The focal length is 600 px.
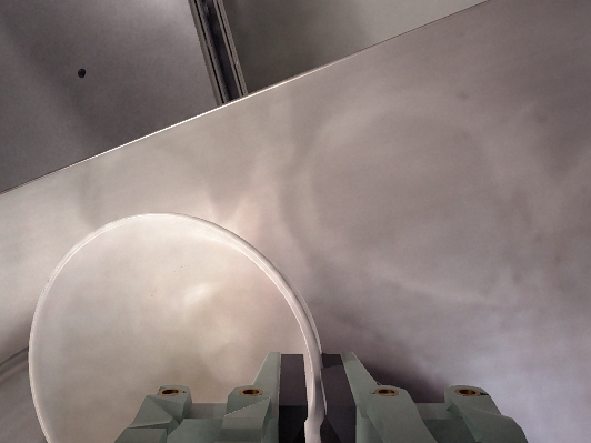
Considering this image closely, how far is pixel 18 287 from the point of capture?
34.6 centimetres

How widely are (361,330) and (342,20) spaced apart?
880mm

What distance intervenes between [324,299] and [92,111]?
1.967 feet

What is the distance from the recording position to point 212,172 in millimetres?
309

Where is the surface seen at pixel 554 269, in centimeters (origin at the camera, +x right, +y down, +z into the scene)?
(11.4, 2.1, 26.5)

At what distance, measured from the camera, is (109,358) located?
0.810ft

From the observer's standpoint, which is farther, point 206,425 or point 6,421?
point 6,421

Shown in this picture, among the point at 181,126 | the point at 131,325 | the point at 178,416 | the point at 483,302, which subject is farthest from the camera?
the point at 181,126

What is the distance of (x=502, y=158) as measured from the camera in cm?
27.0

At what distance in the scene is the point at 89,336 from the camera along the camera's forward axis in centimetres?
23.9

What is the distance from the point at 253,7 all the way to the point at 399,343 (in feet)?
3.125

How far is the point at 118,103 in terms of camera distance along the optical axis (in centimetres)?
78.1

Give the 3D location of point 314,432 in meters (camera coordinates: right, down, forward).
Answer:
(0.006, 0.066, 0.187)

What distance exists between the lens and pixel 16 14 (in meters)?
0.820

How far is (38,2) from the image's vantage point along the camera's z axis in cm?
80.9

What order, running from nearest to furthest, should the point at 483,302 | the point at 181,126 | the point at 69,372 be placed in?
1. the point at 69,372
2. the point at 483,302
3. the point at 181,126

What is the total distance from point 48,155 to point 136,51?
7.42 inches

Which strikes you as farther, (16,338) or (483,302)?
(16,338)

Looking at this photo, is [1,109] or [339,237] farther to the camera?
[1,109]

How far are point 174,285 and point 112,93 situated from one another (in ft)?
1.950

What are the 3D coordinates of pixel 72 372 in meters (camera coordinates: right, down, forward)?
(-0.086, 0.059, 0.233)

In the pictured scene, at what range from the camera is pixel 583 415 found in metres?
0.264

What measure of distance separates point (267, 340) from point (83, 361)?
0.073 metres
